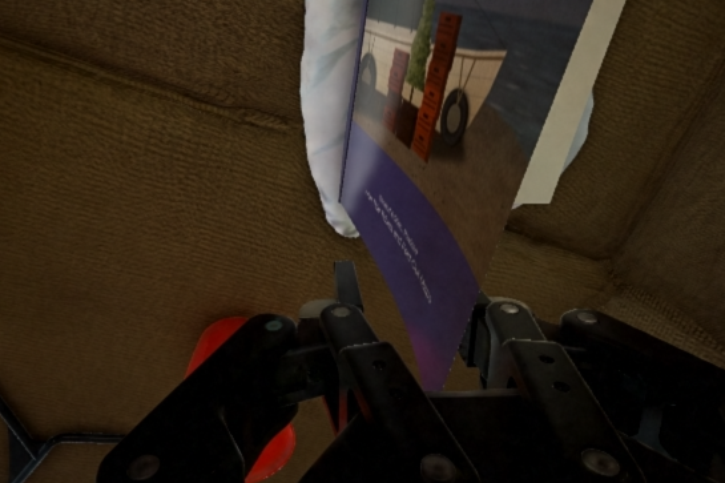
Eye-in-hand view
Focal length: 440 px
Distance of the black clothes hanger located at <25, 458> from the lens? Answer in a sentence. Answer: The black clothes hanger located at <25, 458> appears at a camera distance of 35.1 centimetres.
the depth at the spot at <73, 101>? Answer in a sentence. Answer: From the lens, the spot at <73, 101> is about 25.1 centimetres away.
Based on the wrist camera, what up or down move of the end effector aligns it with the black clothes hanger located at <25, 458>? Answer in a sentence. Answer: For the arm to point straight at the black clothes hanger located at <25, 458>, its up/down shift in the gripper's own frame is 21.3 centimetres down.
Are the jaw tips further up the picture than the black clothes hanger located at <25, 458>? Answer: Yes.
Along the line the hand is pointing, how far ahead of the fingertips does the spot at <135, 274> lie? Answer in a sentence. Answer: Ignoring sideways offset, the spot at <135, 274> is ahead of the fingertips along the approach axis by 11.8 centimetres.
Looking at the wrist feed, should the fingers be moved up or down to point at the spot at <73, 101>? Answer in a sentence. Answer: For pointing at the spot at <73, 101>, the required shift in the wrist image is up.
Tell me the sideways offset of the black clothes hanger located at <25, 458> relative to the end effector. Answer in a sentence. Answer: The sideways correction needed to align the end effector with the black clothes hanger located at <25, 458> is 25.8 centimetres to the left.
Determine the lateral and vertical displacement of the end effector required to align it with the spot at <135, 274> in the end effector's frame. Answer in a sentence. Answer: Move the gripper 14.7 centimetres to the left and 4.7 centimetres down.
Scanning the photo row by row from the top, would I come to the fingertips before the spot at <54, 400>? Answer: Yes.
